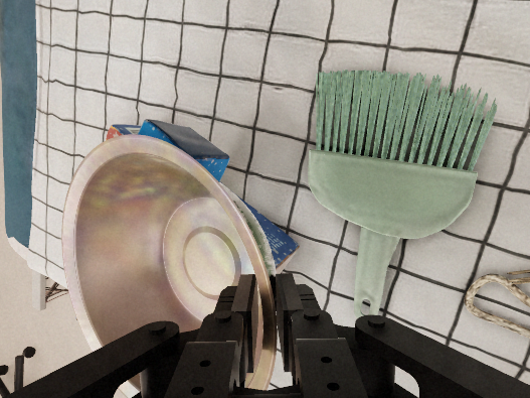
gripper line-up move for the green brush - Right: 89mm and up: 33mm.
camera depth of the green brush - 265mm.
